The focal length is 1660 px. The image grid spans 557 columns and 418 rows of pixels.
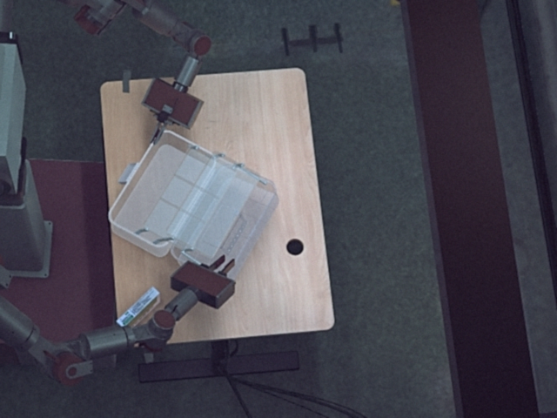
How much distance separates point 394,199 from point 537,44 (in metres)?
0.749

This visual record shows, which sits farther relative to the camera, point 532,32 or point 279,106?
point 532,32

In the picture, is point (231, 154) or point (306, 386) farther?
point (306, 386)

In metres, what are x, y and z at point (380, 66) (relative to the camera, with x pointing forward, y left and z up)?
(5.541, -0.341, 0.475)

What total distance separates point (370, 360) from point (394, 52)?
106.5 centimetres

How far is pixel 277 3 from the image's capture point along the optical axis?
5.602m

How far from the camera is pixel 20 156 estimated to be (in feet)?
13.946

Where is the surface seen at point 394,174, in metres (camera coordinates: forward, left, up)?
(5.415, -0.379, 0.112)

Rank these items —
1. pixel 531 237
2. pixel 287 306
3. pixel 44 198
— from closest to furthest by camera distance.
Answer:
pixel 287 306
pixel 44 198
pixel 531 237

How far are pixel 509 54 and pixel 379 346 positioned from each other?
3.652 ft

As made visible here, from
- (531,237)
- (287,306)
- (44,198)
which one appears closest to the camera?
(287,306)

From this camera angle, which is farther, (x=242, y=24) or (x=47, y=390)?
(x=242, y=24)

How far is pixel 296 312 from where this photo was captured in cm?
461.8

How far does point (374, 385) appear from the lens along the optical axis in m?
5.178

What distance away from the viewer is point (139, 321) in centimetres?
458.5

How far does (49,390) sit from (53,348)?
1098 millimetres

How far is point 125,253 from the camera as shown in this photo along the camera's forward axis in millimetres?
4648

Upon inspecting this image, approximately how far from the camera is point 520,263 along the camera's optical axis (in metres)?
5.332

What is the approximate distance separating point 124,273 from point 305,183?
0.576 metres

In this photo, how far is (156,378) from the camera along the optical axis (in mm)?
5129

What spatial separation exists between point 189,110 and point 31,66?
1.064 m

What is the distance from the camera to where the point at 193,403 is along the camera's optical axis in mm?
5133

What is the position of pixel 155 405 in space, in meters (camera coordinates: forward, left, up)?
(5.126, 0.380, -0.606)
